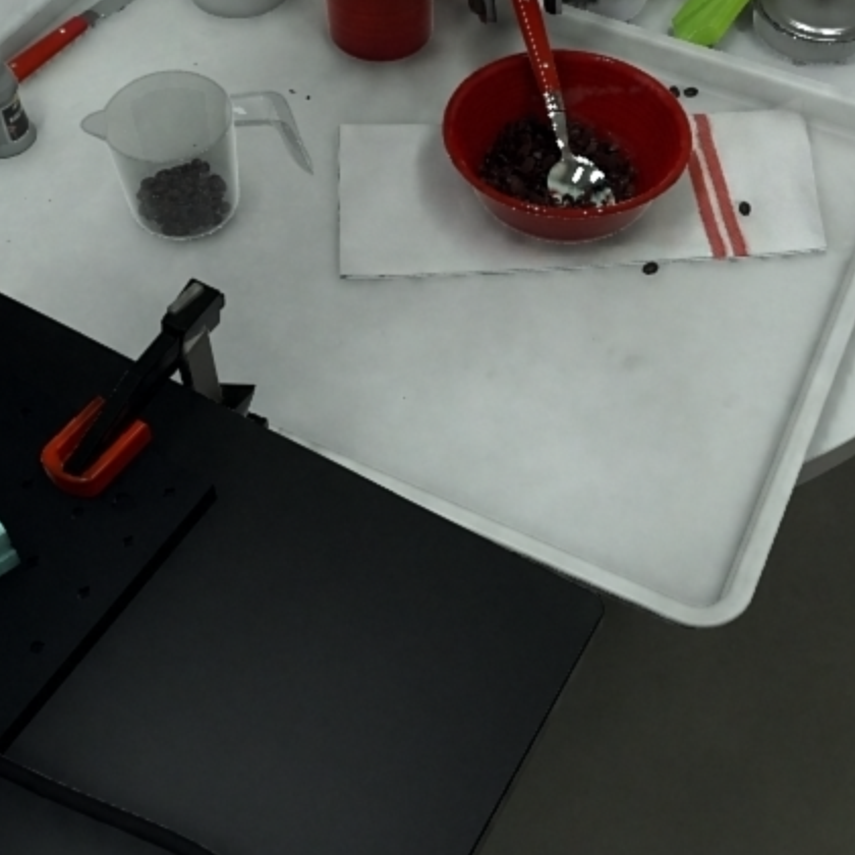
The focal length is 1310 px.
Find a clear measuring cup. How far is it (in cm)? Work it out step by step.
Location: (163, 112)
Opposite edges: (121, 185), (280, 93)
Apparent span = sqrt((280 - 121)^2 + (185 - 93)^2) = 184 px
True span: about 11.5 cm
Depth = focal length * true span / apparent span = 1310 * 11.5 / 184 = 81.9 cm
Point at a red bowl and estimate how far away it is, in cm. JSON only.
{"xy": [640, 100], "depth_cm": 90.2}
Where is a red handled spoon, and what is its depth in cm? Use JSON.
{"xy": [573, 174], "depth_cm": 88.7}
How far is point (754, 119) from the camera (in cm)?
95.7
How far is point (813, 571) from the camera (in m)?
1.545
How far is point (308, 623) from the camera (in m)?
0.503
